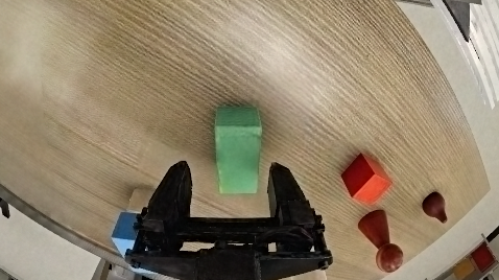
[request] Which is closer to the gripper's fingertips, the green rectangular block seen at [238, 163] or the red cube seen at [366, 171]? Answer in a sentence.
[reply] Checking the green rectangular block seen at [238, 163] against the red cube seen at [366, 171], the one nearer my gripper is the green rectangular block.
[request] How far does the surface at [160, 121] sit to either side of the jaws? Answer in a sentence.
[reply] The arm's lateral step to align the jaws with the surface at [160, 121] is 0.054 m left.
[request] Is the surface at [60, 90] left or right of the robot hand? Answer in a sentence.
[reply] The lateral correction needed for the surface at [60, 90] is to the left.
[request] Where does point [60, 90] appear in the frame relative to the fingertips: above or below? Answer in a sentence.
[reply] Point [60, 90] appears above the fingertips in the frame.
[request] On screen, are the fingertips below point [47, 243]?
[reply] No.
